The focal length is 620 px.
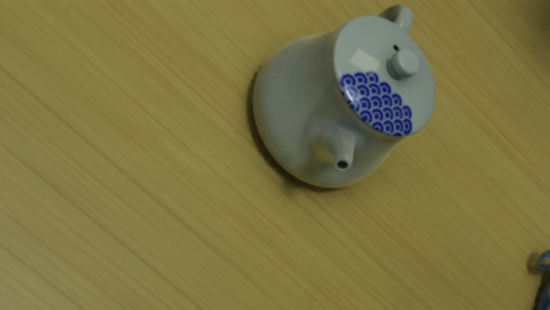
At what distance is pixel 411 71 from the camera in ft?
0.939

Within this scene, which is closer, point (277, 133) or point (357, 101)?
point (357, 101)

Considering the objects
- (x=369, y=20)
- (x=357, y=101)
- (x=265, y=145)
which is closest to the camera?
(x=357, y=101)

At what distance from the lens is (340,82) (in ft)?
0.929

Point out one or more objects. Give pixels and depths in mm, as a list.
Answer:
- white teapot lid [394, 83]: 293 mm

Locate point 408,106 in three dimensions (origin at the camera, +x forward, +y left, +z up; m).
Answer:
(0.296, -0.064, 0.023)

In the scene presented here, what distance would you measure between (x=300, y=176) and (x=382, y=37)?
8.3cm

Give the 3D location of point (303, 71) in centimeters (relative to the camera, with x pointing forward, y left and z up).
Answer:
(30.3, -1.4, 4.1)

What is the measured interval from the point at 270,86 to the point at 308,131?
0.107 ft

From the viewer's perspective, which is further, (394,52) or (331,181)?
(331,181)

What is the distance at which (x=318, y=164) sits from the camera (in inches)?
12.37

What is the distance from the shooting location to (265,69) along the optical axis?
1.072 ft

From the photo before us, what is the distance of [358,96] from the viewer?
0.932 feet

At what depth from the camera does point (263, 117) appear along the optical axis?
31.9 cm

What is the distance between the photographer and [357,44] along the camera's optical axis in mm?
292

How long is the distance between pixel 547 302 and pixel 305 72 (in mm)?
244

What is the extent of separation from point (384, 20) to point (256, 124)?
8.4cm

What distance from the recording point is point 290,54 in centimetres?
31.9
